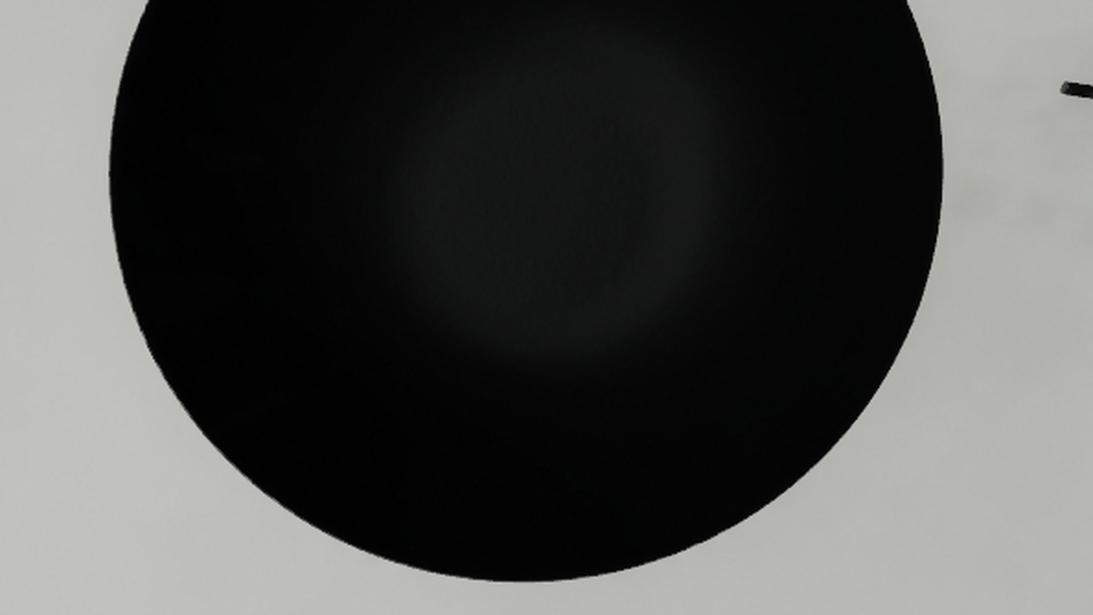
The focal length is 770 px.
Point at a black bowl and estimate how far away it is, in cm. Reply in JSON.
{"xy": [655, 293], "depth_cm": 22.1}
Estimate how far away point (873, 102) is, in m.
0.181
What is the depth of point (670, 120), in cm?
21.8
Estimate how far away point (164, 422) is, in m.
0.216
